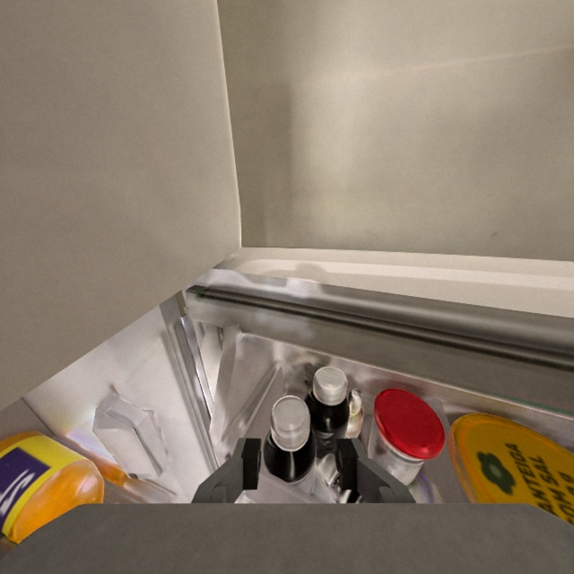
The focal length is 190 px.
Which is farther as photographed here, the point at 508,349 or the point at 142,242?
the point at 508,349

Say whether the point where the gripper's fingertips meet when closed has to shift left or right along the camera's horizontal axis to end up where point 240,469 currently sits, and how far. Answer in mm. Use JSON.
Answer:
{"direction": "left", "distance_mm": 33}

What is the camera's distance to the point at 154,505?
0.248ft

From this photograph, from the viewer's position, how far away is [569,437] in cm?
16.3

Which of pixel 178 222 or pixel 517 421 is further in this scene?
pixel 517 421

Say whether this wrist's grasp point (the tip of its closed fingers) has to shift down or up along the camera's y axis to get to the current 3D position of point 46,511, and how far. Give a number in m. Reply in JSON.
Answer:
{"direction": "down", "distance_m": 0.226}

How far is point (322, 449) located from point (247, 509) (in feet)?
0.470

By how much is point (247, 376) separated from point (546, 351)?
0.185 metres

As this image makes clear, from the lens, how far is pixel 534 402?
0.305 feet

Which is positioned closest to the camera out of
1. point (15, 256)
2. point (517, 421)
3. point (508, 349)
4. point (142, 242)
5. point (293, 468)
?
point (15, 256)

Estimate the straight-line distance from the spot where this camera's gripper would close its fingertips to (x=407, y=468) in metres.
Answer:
0.112

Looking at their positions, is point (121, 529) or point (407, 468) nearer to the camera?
point (121, 529)

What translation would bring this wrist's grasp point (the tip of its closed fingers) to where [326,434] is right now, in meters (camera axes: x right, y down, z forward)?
(0.029, 0.031, 0.050)

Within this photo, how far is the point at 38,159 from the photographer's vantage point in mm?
37

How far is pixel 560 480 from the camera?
13.5cm

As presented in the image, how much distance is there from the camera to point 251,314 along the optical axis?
13.9 centimetres

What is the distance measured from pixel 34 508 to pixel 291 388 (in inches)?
16.58

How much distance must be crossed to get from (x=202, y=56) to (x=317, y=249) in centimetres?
15.4

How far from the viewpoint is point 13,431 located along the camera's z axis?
39.0 cm

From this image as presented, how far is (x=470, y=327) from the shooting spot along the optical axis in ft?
0.330

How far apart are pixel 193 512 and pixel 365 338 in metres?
0.108

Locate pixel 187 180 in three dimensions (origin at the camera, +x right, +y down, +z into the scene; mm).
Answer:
(-43, -46, 82)

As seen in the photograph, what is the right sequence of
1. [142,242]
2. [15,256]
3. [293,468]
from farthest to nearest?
[293,468] → [142,242] → [15,256]

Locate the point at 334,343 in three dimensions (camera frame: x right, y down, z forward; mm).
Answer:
(30, 37, 123)

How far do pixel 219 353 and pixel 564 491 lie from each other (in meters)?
0.267

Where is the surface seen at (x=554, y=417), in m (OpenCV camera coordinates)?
(0.227, 0.111, 0.161)

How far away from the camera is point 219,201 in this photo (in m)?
0.112
